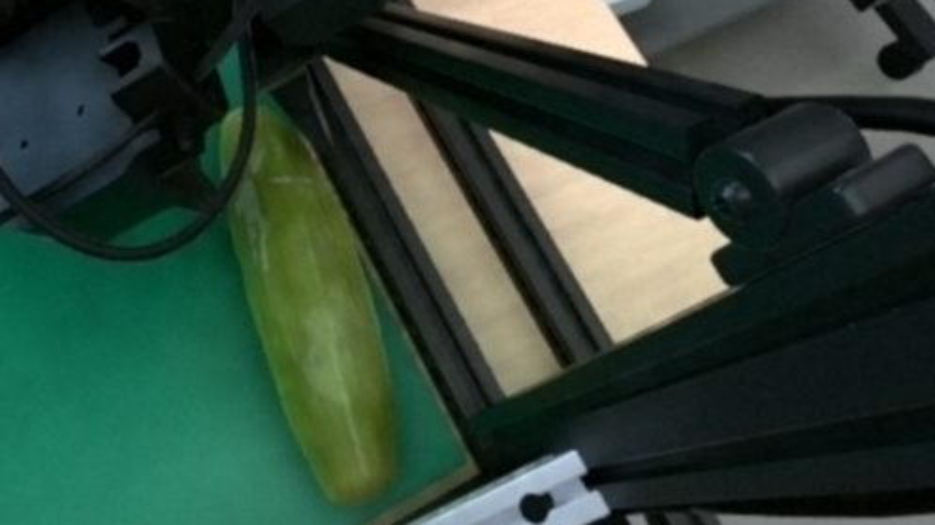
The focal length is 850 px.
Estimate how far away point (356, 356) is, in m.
0.312
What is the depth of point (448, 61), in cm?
23.3
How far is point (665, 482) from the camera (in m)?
0.212
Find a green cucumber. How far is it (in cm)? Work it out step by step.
Pixel: (316, 249)
Edges: (255, 322), (368, 287)
Apparent size = √((368 − 255)² + (322 − 287)²) = 118 px
Real size ≈ 4.5 cm
Depth = focal length × real size ÷ apparent size = 850 × 4.5 ÷ 118 = 32.4 cm
